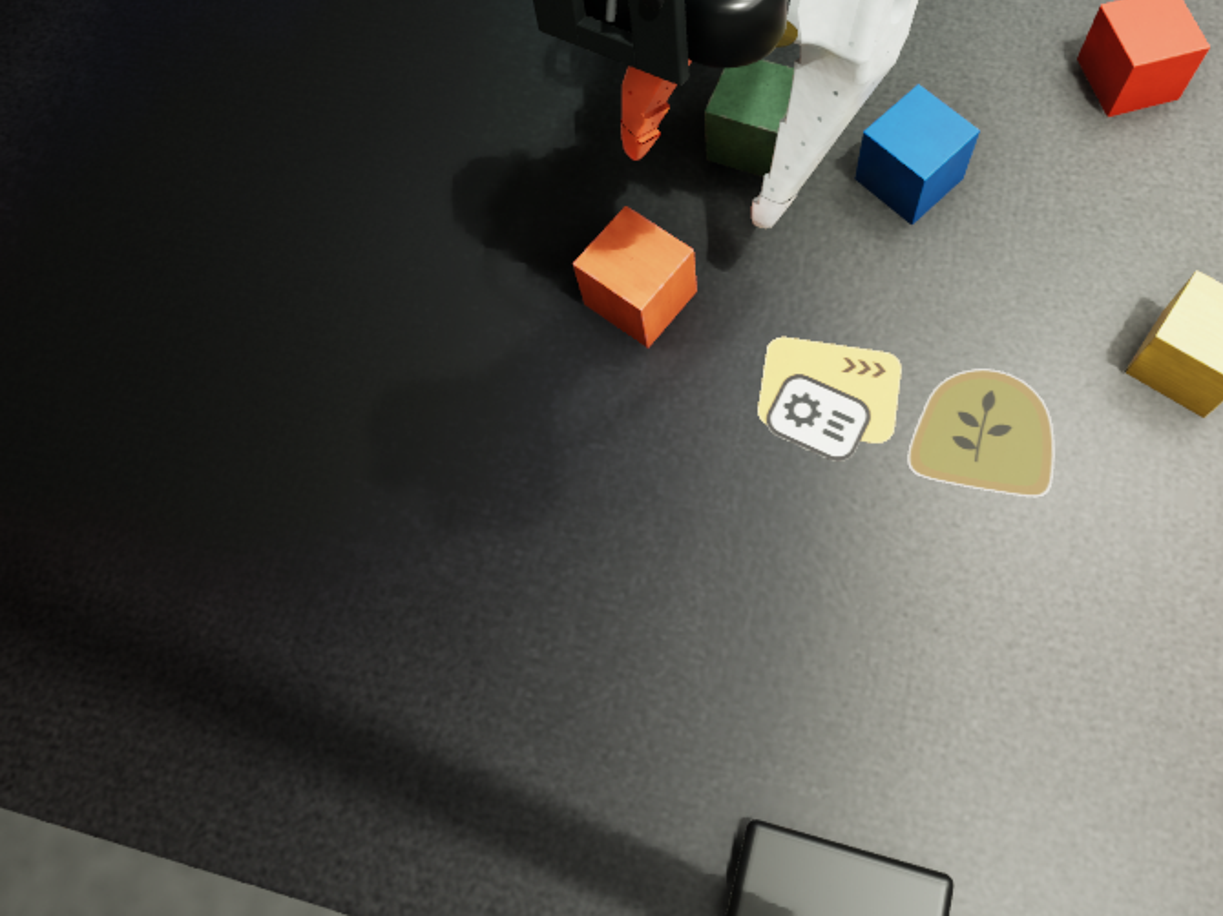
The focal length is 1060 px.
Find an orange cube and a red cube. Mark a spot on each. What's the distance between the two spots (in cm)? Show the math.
Orange cube: at (621, 278), depth ≈ 35.1 cm
Red cube: at (1152, 48), depth ≈ 38.0 cm
Offset in the image plane ≈ 20.8 cm
Depth offset = 38.0 - 35.1 = 2.9 cm
Distance = sqrt(offset in the image plane^2 + depth offset^2) = sqrt(20.8^2 + 2.9^2) = 21.0 cm
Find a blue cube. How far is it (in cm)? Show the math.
Location: (909, 170)
Edges: (878, 198), (950, 109)
Apparent size = sqrt((950 - 878)^2 + (198 - 109)^2) = 114 px
Real size ≈ 4.1 cm
Depth = focal length * real size / apparent size = 1060 * 4.1 / 114 = 38.1 cm
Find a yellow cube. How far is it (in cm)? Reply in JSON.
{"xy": [1209, 347], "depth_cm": 33.5}
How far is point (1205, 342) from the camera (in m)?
0.336
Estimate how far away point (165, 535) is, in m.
0.353
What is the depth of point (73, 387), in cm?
37.5
